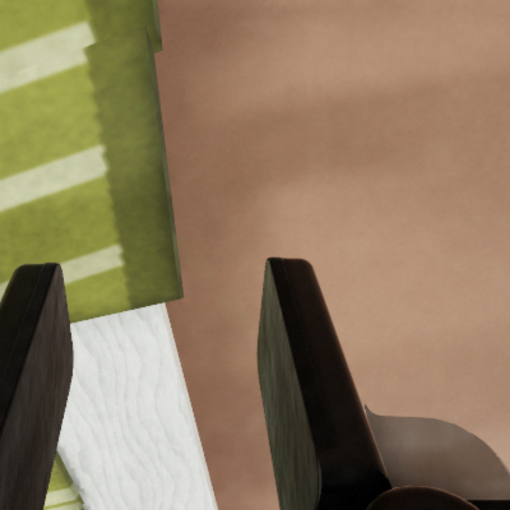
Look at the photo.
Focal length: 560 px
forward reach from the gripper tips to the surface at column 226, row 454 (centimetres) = 16.9
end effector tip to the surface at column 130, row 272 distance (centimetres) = 6.3
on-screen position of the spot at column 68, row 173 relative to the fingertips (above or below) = above
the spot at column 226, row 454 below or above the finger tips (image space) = below
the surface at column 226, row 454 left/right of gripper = right
